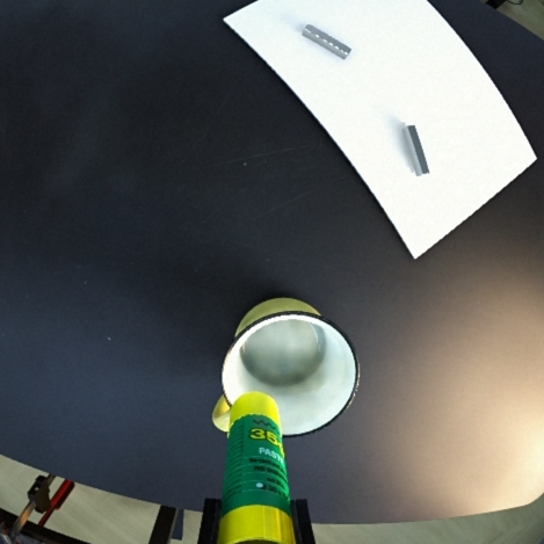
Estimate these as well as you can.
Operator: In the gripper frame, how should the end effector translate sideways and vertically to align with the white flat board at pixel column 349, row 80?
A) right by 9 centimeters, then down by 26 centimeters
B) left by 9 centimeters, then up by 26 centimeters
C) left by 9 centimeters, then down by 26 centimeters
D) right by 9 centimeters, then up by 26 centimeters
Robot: D
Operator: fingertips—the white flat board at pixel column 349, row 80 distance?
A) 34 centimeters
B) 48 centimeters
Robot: A
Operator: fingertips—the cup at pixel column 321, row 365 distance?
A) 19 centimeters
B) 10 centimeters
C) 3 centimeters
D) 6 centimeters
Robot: A
